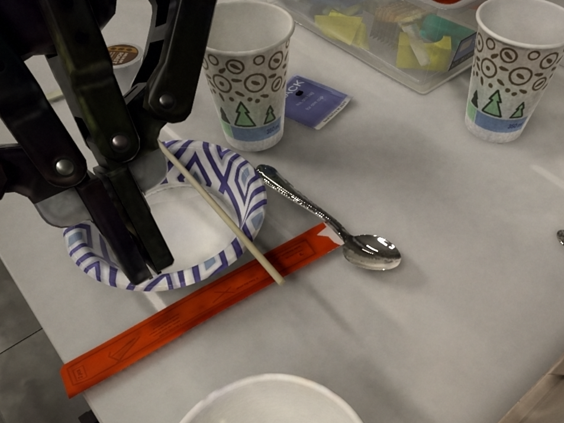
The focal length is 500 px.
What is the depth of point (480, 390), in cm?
33.4
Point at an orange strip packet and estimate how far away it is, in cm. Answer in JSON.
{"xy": [128, 348], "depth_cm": 34.4}
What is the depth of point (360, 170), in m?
0.474
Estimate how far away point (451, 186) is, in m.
0.461
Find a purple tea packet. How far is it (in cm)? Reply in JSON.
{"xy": [309, 108], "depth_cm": 52.9}
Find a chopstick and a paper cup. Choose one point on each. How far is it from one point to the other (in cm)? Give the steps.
Chopstick: at (195, 183), depth ≈ 39.9 cm
Paper cup: at (240, 52), depth ≈ 39.3 cm
Difference across the image ≈ 10.8 cm
Depth difference = 39.9 - 39.3 = 0.6 cm
Straight-line distance = √(difference across the image² + depth difference²) = √(10.8² + 0.6²) = 10.8 cm
